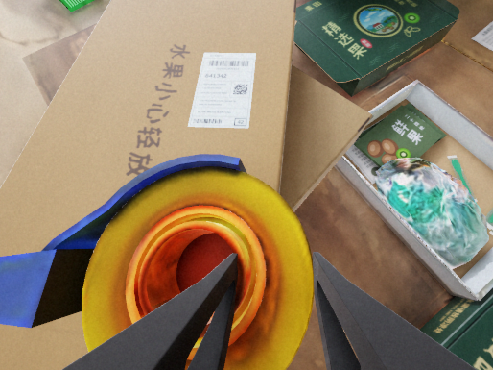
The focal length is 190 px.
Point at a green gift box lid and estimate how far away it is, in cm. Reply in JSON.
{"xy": [394, 20], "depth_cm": 64.2}
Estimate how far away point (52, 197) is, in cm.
21.4
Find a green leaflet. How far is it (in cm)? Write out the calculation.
Location: (378, 141)
Opposite edges: (382, 120), (412, 157)
Size in pixels = sqrt((412 - 382)**2 + (157 - 120)**2) = 48 px
Real size ~ 13.3 cm
Distance = focal length * real size / size in pixels = 190 * 13.3 / 48 = 52.6 cm
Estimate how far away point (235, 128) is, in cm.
23.9
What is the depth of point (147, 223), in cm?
11.8
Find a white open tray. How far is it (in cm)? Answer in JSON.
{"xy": [485, 170], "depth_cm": 53.5}
